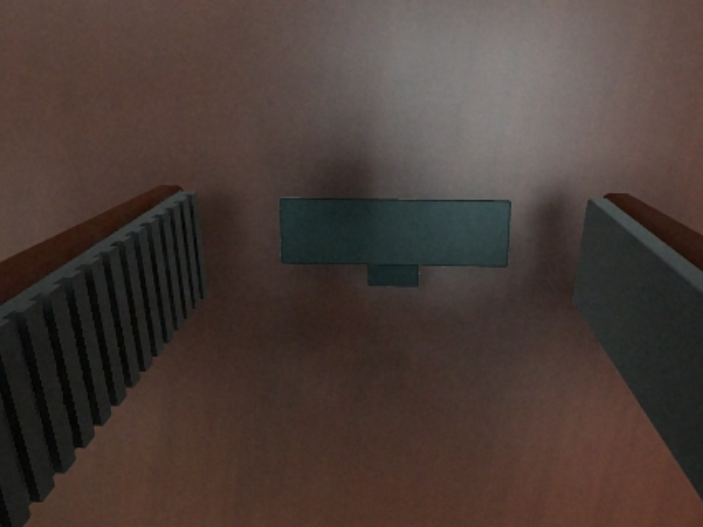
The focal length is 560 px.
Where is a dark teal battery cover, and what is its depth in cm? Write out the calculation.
Pixel: (331, 235)
Endpoints: (281, 242), (509, 242)
Apparent size = 509 − 281 = 228 px
Real size ≈ 5.3 cm
Distance from the camera = focal length × real size / apparent size = 560 × 5.3 / 228 = 13.0 cm
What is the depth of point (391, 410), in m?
0.14
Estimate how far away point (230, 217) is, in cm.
13.4
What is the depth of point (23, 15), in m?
0.13
